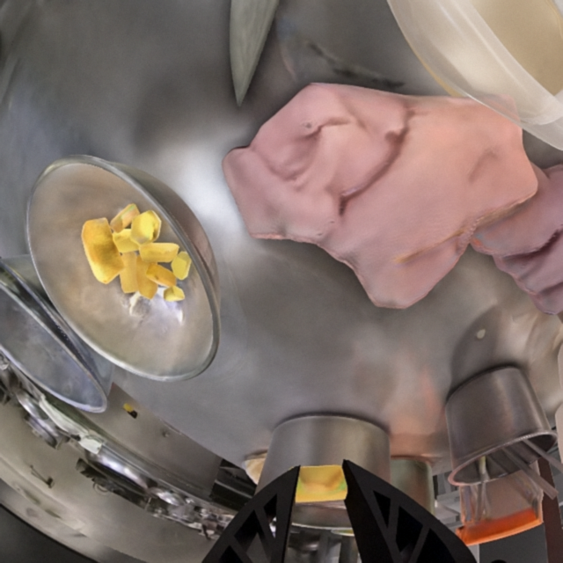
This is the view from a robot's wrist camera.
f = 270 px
Need to align with the pink cloth seen at 435,155: what's my horizontal and vertical correction?
A) left by 0.049 m and down by 0.118 m
B) right by 0.049 m and up by 0.118 m
C) left by 0.049 m and up by 0.118 m
D) right by 0.049 m and down by 0.118 m
B)
camera to the pink cloth seen at 435,155 distance pls
A) 0.048 m
B) 0.354 m
C) 0.182 m
D) 0.093 m
D)
Which way should I jog the tool to line it up with the steel bowl seen at 37,341, left or right?
A) left
B) right
A)
Would the gripper still be short of the steel bowl seen at 37,341 after advancing 0.08 m in the direction it points?
A) Yes
B) No
A)
